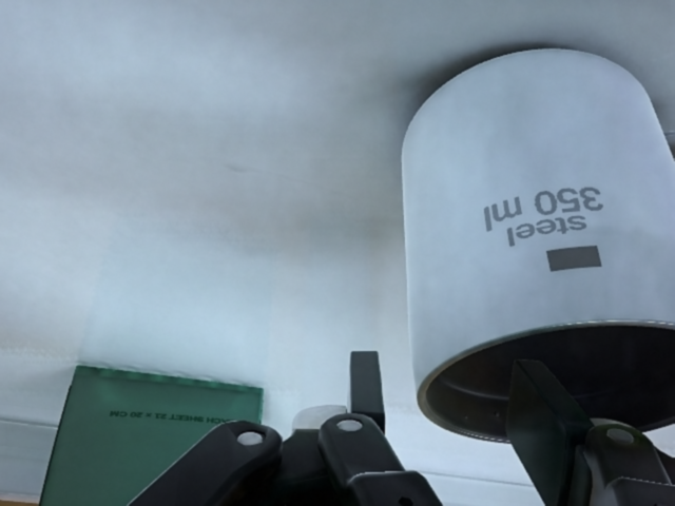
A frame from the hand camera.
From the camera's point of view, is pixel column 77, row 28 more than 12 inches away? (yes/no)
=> No.
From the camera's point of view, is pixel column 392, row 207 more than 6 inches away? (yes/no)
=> Yes.
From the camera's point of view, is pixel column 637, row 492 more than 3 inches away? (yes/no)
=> Yes.
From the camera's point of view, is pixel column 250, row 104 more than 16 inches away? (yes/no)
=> No.
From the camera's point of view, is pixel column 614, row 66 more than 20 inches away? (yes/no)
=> No.
